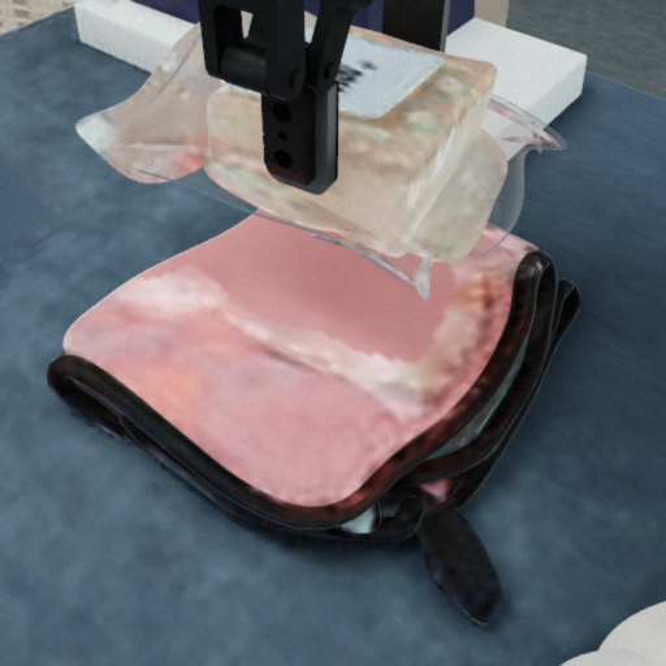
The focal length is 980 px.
camera range to the spot at (182,262): 387mm
direct distance the spot at (239,315)–the spot at (402,232): 85mm
nearest to cam (the spot at (433,12)|the spot at (43,220)): the spot at (433,12)
depth at the spot at (156,450): 333mm
camera range to the spot at (596,281): 425mm
